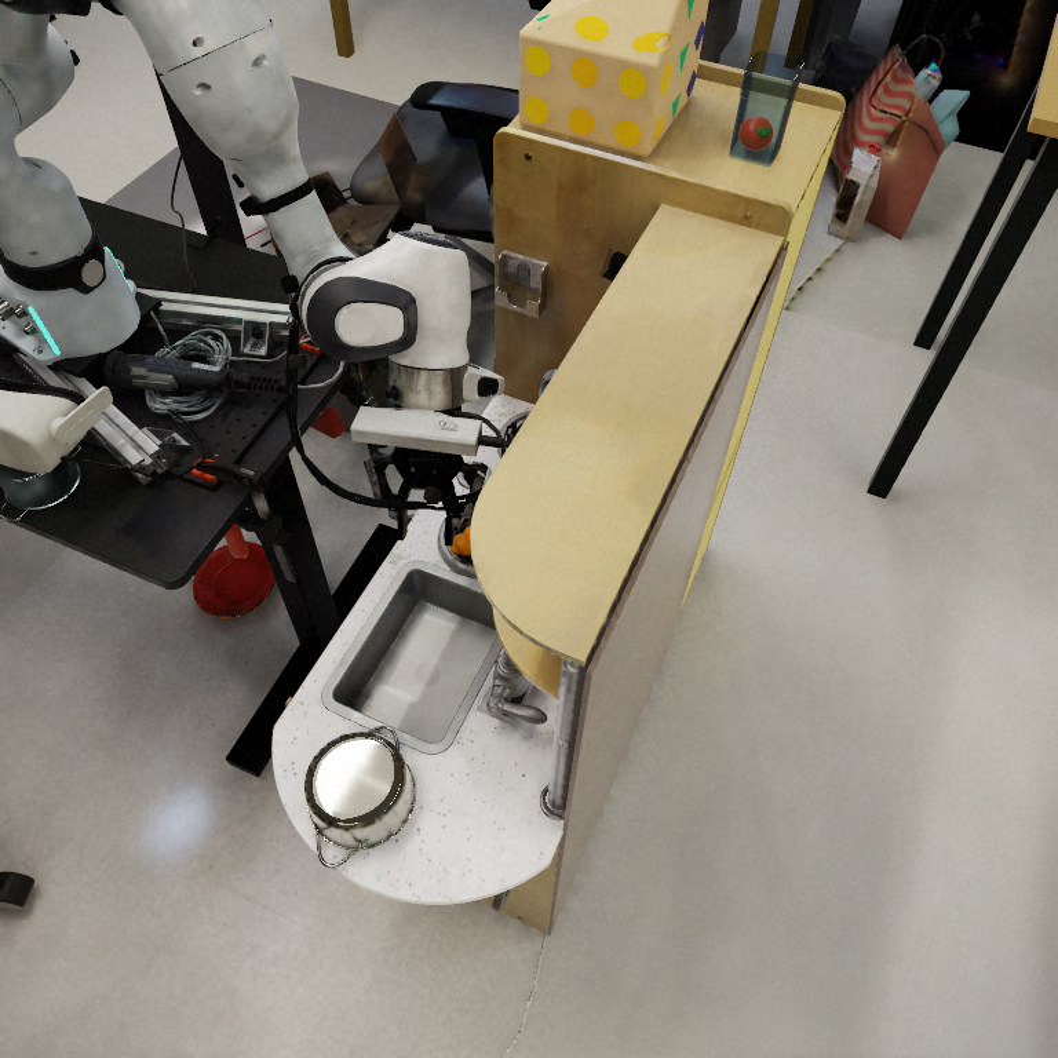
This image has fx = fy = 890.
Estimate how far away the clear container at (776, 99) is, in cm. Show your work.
Physical size ≈ 6.4 cm
Edges: (738, 102), (789, 114)
Size in the image = √((789 - 738)² + (114 - 102)²) = 52 px
Distance from the camera = focal length × physical size / size in the image = 890 × 6.4 / 52 = 109.5 cm
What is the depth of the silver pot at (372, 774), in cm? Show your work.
Physical size ≈ 13.3 cm
Edges: (345, 734), (373, 847)
Size in the image = √((373 - 345)² + (847 - 734)²) = 116 px
Distance from the camera = focal length × physical size / size in the image = 890 × 13.3 / 116 = 102.0 cm
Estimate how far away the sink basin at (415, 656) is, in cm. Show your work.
Physical size ≈ 23.0 cm
Edges: (382, 725), (460, 576)
Size in the image = √((460 - 382)² + (725 - 576)²) = 168 px
Distance from the camera = focal length × physical size / size in the image = 890 × 23.0 / 168 = 121.8 cm
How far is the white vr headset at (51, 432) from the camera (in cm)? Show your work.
Physical size ≈ 10.3 cm
Edges: (48, 472), (56, 387)
Size in the image = √((56 - 48)² + (472 - 387)²) = 85 px
Distance from the camera = focal length × physical size / size in the image = 890 × 10.3 / 85 = 107.8 cm
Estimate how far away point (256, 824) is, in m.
1.614
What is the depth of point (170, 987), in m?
1.456
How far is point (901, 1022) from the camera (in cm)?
144.4
